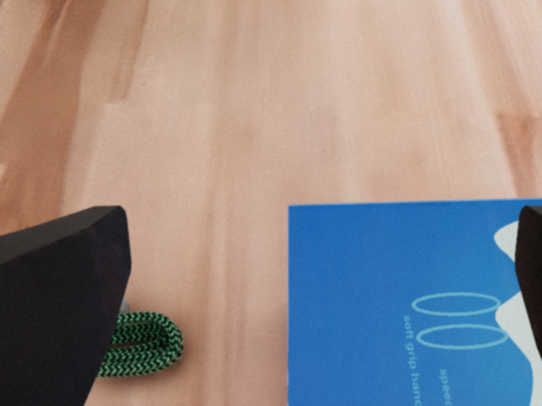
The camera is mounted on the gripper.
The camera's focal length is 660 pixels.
To center pixel 486,249 on the gripper's axis, what sideways and vertical motion is required? I need it in cm. No need to be exact. Number only. Count left and up as positive.

(-6, -6)

Would pixel 486,249 remain out ahead of the end effector after it moves 24 centimetres forward? Return a boolean.

False

What's the sideways correction so the jaws line up with pixel 168,266? I need it in cm. No need to be exact. Number only. Use signs: + is left.

7

you need to point at pixel 168,266 - up or down in your camera picture?

down

